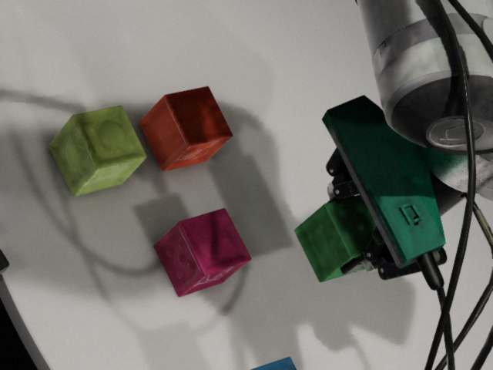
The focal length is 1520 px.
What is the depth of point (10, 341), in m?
2.105
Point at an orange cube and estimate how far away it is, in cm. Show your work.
Position in the image: (189, 137)
Endpoints: (150, 144), (221, 110)
Size in the image = √((221 − 150)² + (144 − 110)²) = 79 px
Actual size ≈ 7.3 cm
Distance = focal length × actual size ÷ size in the image = 1520 × 7.3 ÷ 79 = 140.5 cm
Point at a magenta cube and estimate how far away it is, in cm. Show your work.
Position in the image: (192, 252)
Endpoints: (164, 270), (238, 233)
Size in the image = √((238 − 164)² + (270 − 233)²) = 83 px
Actual size ≈ 7.3 cm
Distance = focal length × actual size ÷ size in the image = 1520 × 7.3 ÷ 83 = 133.7 cm
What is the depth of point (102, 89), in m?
1.414
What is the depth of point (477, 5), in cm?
106.9
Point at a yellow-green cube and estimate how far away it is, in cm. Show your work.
Position in the image: (100, 156)
Endpoints: (59, 168), (134, 131)
Size in the image = √((134 − 59)² + (168 − 131)²) = 84 px
Actual size ≈ 7.4 cm
Distance = focal length × actual size ÷ size in the image = 1520 × 7.4 ÷ 84 = 133.9 cm
